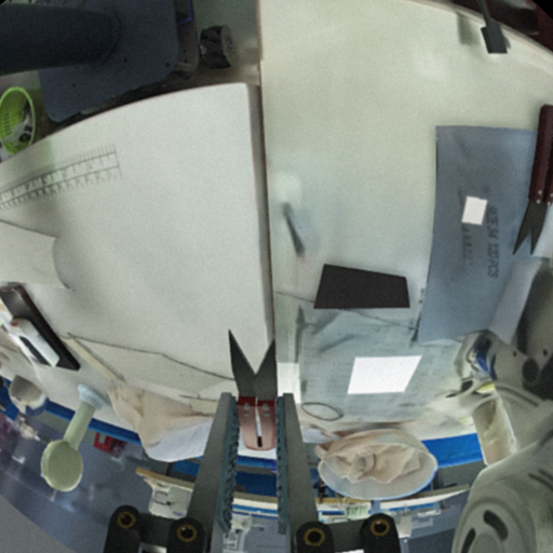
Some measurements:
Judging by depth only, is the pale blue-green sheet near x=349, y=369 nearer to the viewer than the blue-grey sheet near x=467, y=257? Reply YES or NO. NO
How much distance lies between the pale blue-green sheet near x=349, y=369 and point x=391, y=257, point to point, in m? 0.130m
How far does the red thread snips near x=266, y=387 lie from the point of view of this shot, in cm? 10.4cm
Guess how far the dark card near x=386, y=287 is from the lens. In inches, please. 7.3in
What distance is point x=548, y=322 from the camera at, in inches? 4.6in
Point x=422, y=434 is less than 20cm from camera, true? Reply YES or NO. NO
